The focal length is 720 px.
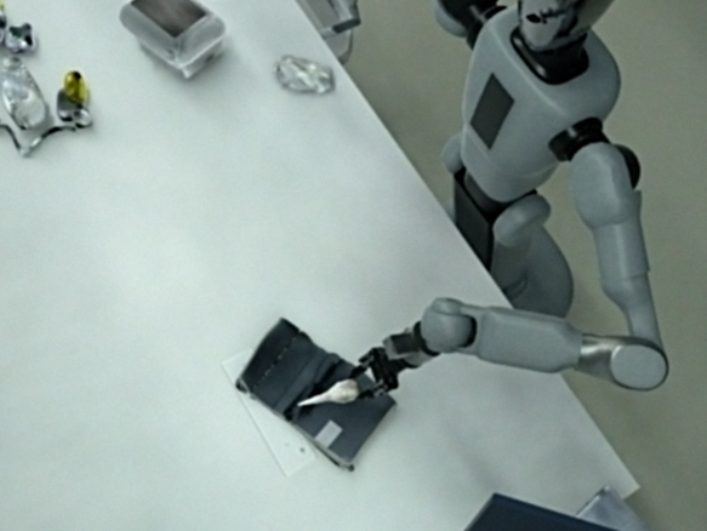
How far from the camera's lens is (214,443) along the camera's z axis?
5.174 ft

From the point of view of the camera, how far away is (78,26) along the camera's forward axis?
78.96 inches

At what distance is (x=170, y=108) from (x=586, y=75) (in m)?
1.094

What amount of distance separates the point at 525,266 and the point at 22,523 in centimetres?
144.8

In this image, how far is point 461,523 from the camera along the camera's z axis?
150.3cm

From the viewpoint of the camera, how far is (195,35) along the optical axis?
6.065 ft

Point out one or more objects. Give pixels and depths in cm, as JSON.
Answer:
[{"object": "white plastic container", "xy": [165, 30], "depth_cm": 183.4}]

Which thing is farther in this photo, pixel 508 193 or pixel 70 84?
pixel 70 84

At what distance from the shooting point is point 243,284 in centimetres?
172.1

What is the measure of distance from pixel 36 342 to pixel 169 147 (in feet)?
1.793

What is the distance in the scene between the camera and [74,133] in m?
1.877

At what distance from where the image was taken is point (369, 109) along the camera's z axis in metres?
1.917

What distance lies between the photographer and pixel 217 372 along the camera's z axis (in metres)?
1.638

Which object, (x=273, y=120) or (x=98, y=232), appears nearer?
(x=98, y=232)

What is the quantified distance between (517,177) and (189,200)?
807 mm

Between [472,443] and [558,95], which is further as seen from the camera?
[472,443]

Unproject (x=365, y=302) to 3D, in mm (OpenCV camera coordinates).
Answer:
(32, 87, 1703)

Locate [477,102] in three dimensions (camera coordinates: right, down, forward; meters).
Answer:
(0.236, -0.309, 1.359)
